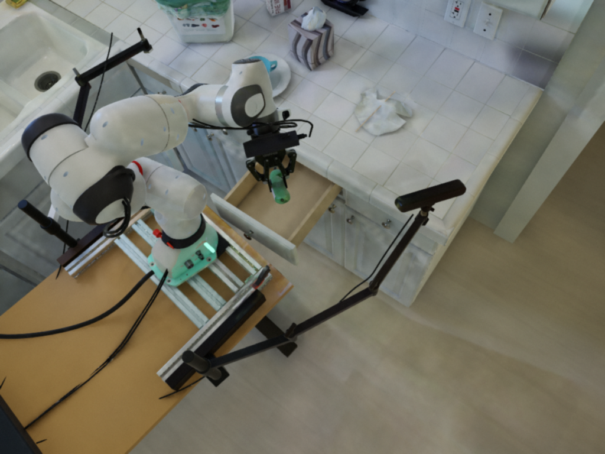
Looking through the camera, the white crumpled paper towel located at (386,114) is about 1.51 m away.
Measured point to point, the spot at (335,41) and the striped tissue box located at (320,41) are 0.15 m apart.
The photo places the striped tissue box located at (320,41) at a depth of 1.56 m.
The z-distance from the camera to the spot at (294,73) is 1.65 m.
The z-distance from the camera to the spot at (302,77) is 1.64 m.
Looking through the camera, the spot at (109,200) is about 0.81 m away.
